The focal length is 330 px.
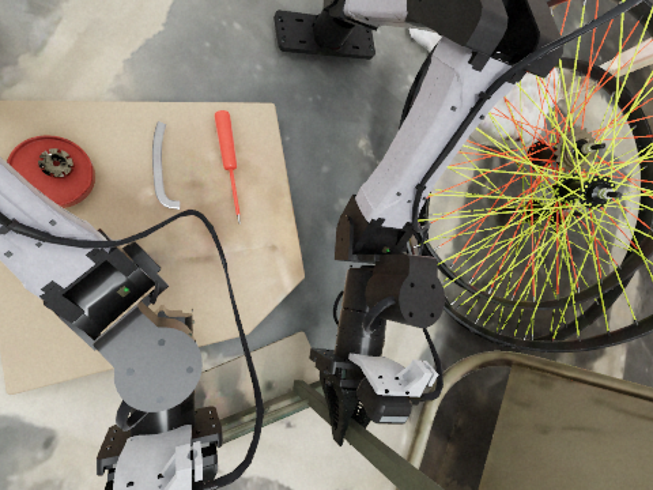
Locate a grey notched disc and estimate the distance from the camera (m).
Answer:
(44, 155), 0.375 m

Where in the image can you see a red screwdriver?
(229, 147)

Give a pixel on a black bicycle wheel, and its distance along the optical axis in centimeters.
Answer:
[597, 185], 53.4 centimeters

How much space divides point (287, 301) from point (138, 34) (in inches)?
19.09

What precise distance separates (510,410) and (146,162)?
636mm

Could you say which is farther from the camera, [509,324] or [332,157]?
[509,324]

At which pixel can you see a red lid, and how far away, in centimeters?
(80, 187), 39.7 centimeters

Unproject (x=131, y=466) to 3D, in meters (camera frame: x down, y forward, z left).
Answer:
(0.165, 0.231, 0.147)

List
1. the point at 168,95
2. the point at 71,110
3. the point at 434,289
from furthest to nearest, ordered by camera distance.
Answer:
the point at 168,95 → the point at 71,110 → the point at 434,289

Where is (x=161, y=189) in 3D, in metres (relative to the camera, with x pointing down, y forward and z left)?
(-0.079, 0.450, 0.240)

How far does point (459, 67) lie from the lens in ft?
0.90

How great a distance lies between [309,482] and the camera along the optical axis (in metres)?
0.54

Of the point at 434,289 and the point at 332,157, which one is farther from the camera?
the point at 332,157

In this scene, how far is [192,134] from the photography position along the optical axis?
1.582 ft

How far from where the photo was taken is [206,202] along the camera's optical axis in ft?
1.58

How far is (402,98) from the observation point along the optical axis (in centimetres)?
70.5

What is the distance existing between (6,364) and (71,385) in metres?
0.08

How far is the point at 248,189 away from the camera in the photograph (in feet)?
1.68

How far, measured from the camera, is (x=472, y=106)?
297mm

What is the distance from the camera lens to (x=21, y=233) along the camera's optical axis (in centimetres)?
20.2

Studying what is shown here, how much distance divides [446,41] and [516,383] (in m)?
0.47
